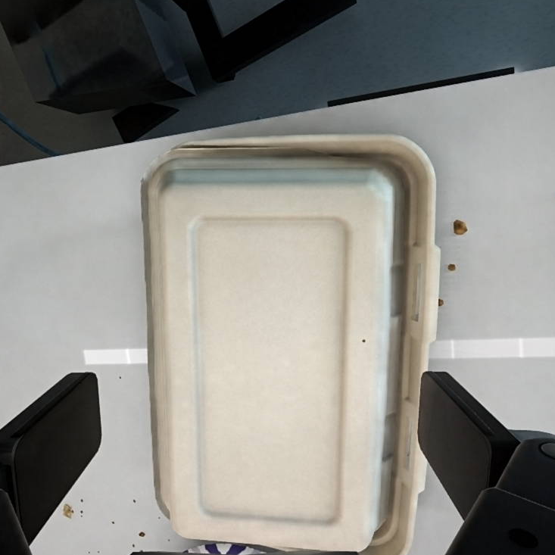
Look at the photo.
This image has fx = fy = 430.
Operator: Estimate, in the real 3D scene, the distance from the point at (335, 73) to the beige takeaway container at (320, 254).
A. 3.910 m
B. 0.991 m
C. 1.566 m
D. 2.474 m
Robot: B
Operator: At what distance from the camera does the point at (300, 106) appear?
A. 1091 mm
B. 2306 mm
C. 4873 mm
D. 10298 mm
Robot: A
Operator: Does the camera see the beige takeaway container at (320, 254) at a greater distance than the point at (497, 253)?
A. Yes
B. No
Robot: B
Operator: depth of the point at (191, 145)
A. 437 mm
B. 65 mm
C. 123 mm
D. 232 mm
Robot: D
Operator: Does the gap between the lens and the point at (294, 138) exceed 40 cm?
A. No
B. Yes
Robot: A
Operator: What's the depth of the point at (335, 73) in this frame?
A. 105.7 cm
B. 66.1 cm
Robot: A
